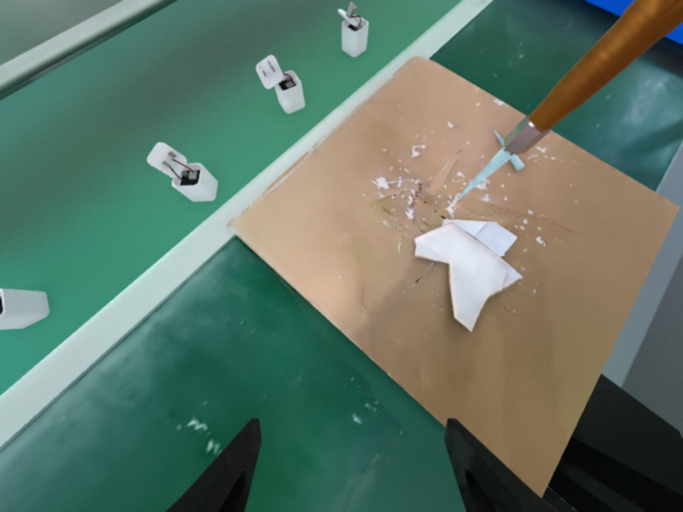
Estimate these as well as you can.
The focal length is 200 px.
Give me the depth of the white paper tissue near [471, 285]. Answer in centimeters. In camera coordinates, the white paper tissue near [471, 285] has a depth of 21.5 centimeters.
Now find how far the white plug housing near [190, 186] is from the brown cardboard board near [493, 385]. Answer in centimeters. The distance separating the brown cardboard board near [493, 385] and the white plug housing near [190, 186] is roughly 37.3 centimeters.
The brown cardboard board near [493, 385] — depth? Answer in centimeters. From the viewpoint of this photo, the brown cardboard board near [493, 385] is 19.5 centimeters away.
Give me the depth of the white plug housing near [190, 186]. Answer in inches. The estimated depth of the white plug housing near [190, 186] from the camera is 9.0 inches.
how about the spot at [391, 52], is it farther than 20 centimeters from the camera Yes
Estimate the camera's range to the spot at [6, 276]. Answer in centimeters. The estimated depth of the spot at [6, 276] from the camera is 23.2 centimeters.
